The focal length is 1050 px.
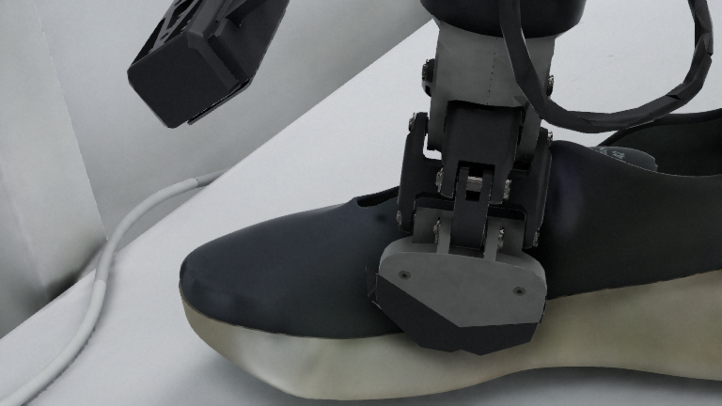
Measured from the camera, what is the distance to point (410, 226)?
36.7cm

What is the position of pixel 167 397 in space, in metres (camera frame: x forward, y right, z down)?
(0.455, -0.084, 0.084)

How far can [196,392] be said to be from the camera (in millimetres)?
454

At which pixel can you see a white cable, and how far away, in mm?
[89,323], 509 mm

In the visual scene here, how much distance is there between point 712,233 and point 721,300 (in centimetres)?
2.9

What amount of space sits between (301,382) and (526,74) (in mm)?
164

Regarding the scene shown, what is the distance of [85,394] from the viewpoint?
467mm

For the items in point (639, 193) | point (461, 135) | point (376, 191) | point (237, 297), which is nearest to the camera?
point (461, 135)

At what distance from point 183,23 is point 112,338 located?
0.682 feet

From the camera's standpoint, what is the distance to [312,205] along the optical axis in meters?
0.599

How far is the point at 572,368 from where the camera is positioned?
427 millimetres

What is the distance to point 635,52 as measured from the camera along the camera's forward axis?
2.400 feet

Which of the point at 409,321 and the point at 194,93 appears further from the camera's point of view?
the point at 409,321

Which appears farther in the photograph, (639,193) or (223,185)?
(223,185)

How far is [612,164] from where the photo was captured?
1.206ft

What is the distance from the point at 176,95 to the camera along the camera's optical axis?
13.59 inches

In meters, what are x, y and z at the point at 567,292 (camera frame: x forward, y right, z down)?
(0.386, 0.076, 0.033)

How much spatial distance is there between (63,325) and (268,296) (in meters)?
0.168
